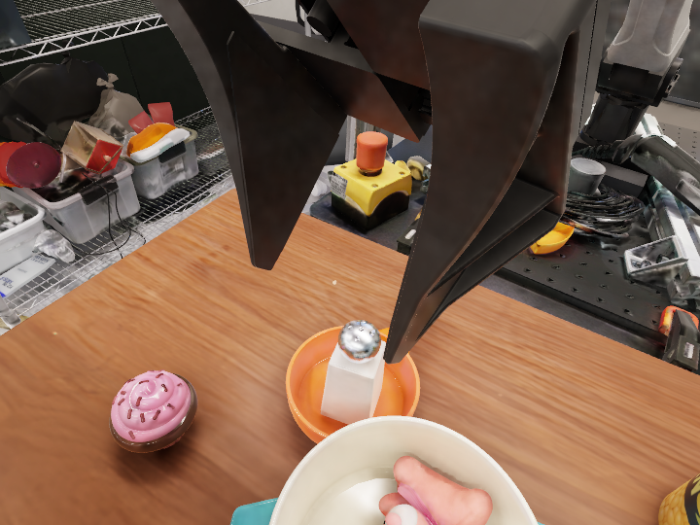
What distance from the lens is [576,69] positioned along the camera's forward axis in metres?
0.07

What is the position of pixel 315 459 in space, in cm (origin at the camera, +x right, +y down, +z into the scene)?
(-1.8, 10.1, 21.2)

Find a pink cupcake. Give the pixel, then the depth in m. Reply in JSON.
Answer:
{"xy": [157, 406], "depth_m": 0.239}

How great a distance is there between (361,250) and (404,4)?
0.34 metres

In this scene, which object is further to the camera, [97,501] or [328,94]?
[97,501]

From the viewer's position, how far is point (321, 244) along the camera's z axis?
42.2 cm

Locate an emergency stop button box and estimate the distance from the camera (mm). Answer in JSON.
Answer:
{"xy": [368, 203], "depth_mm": 490}

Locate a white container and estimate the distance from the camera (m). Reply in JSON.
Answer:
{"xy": [354, 346], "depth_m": 0.231}

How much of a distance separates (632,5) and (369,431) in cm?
48.6

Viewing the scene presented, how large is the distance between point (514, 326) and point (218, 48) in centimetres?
31.5

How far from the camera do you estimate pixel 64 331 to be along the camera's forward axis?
331mm

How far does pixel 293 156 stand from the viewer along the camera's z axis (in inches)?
6.61

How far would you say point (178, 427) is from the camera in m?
0.25

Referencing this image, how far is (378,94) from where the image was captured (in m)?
0.14

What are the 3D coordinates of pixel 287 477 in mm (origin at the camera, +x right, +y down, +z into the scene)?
(-39, 134, 255)

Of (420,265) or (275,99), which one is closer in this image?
(420,265)

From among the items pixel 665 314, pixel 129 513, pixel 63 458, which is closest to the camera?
pixel 129 513

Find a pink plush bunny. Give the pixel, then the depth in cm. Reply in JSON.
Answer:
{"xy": [432, 515], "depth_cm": 21.7}

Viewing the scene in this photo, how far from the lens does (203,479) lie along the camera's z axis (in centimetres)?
25.3

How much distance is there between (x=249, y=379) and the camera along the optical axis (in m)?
0.30

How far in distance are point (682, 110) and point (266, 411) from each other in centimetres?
106.9
